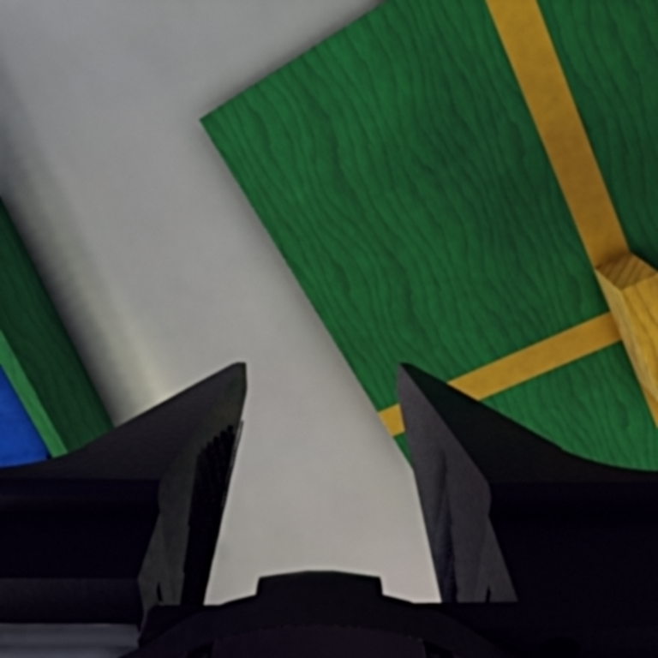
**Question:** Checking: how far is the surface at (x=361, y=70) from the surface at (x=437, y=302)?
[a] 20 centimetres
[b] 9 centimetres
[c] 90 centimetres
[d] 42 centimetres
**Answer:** [b] 9 centimetres

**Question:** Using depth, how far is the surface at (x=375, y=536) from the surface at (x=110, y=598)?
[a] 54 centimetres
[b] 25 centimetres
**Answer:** [b] 25 centimetres

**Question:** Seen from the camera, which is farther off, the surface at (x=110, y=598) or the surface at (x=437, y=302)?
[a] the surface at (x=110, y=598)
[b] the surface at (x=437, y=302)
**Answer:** [b] the surface at (x=437, y=302)

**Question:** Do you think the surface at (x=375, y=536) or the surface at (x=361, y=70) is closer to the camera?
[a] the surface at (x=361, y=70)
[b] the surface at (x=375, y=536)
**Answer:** [a] the surface at (x=361, y=70)

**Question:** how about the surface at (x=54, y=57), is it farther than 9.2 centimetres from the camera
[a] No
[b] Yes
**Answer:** [b] Yes

